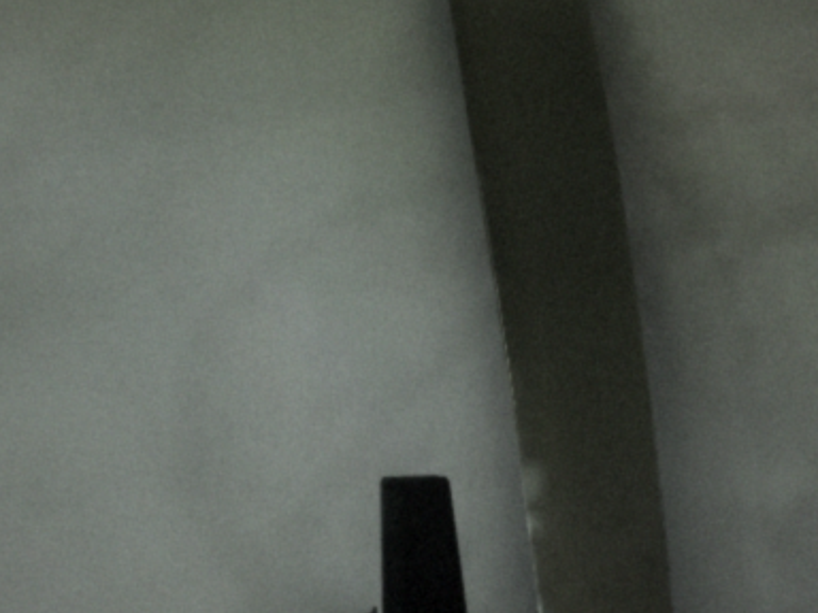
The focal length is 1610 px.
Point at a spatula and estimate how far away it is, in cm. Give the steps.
Pixel: (554, 330)
Edge pixels: (494, 296), (634, 275)
Apparent size = √((634 - 494)² + (296 - 275)²) = 142 px
Actual size ≈ 1.9 cm
Depth = focal length × actual size / apparent size = 1610 × 1.9 / 142 = 21.5 cm
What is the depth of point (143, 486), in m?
0.215
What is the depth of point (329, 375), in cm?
22.7
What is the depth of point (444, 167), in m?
0.255
